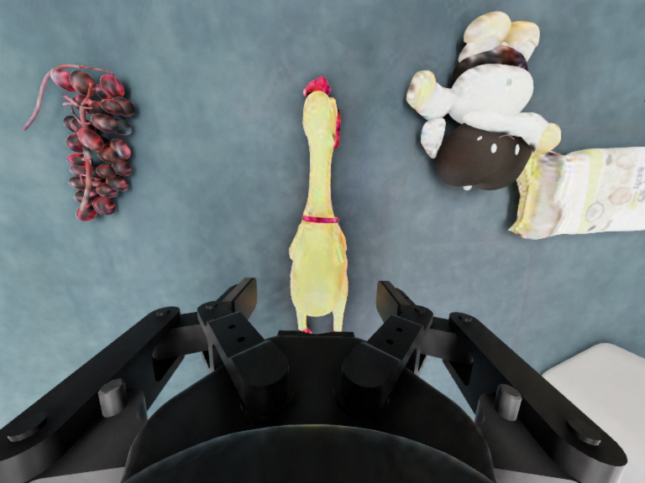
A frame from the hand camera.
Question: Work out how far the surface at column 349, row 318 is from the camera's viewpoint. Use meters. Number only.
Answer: 0.295

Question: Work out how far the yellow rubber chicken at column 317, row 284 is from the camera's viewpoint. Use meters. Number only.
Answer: 0.212

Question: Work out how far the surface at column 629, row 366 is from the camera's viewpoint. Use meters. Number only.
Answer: 0.271

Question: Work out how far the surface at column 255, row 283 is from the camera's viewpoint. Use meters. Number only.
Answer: 0.141

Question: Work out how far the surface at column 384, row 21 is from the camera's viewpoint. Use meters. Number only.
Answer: 0.225

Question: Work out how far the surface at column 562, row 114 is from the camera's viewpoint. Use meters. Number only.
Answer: 0.248

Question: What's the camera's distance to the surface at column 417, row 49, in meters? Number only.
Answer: 0.231

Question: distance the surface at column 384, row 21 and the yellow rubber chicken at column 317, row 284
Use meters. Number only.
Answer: 0.299

